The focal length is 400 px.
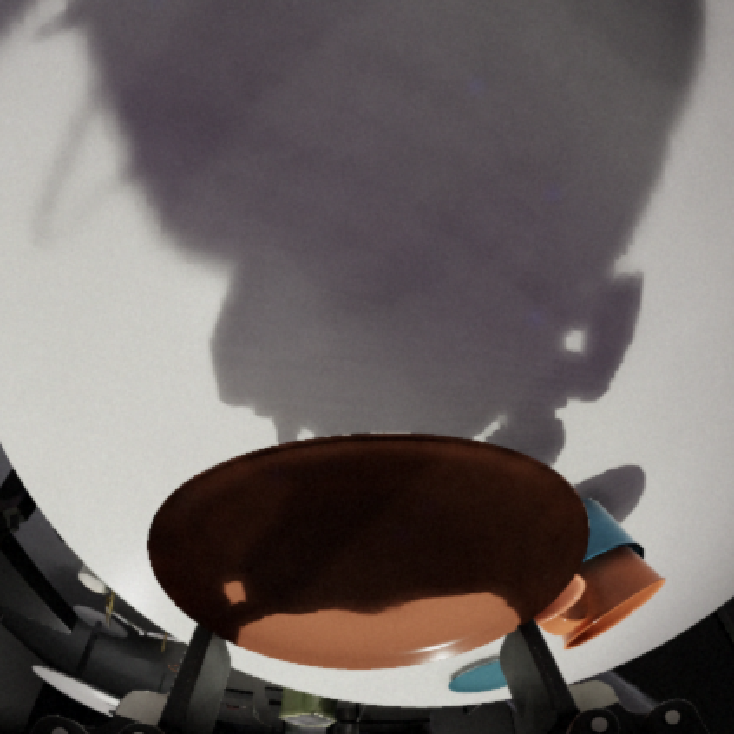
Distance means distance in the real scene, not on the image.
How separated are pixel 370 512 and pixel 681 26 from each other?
207mm

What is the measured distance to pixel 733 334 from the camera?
0.488 feet

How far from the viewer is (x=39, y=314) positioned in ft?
0.439

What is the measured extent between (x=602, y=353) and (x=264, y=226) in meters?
0.141

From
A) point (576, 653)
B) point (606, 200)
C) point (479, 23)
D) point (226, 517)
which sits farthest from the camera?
point (576, 653)

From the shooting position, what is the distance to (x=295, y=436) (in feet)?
0.533

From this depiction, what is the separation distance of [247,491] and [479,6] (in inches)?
6.02

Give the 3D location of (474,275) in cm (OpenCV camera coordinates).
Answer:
(3.7, -3.1, 13.4)

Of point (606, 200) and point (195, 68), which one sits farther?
point (606, 200)

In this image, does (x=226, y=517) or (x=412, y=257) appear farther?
(x=412, y=257)

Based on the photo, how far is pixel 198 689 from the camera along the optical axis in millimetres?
72

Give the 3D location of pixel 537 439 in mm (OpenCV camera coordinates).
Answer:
(76, 33, 169)

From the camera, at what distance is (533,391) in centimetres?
15.7

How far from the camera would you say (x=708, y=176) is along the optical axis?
11.4cm

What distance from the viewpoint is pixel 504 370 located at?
0.152 meters

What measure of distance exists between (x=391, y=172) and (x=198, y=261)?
0.236 ft

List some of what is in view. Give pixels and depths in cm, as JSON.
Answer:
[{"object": "orange plate", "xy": [491, 516], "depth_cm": 7.6}, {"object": "blue plate", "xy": [472, 682], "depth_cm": 31.5}]

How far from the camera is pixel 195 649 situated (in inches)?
3.21
